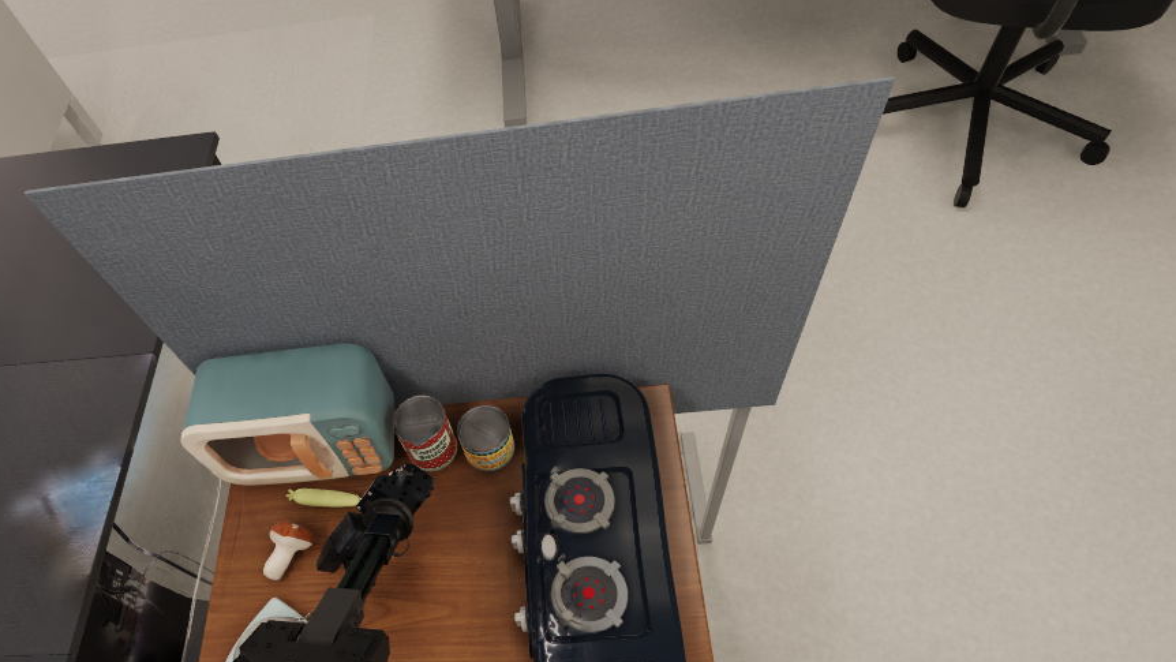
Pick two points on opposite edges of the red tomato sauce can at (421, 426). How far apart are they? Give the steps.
Physical size ≈ 10.2 cm
Endpoints: (408, 398), (442, 467)
Size in the image = sqrt((442 - 408)^2 + (467 - 398)^2) = 77 px
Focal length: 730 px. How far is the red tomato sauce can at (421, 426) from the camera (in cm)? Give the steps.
Depth = focal length * physical size / size in the image = 730 * 10.2 / 77 = 96.7 cm
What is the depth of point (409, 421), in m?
0.896
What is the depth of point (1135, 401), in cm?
156.4
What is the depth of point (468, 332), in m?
0.865
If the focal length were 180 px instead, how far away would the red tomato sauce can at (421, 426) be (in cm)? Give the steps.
Depth = focal length * physical size / size in the image = 180 * 10.2 / 77 = 23.8 cm
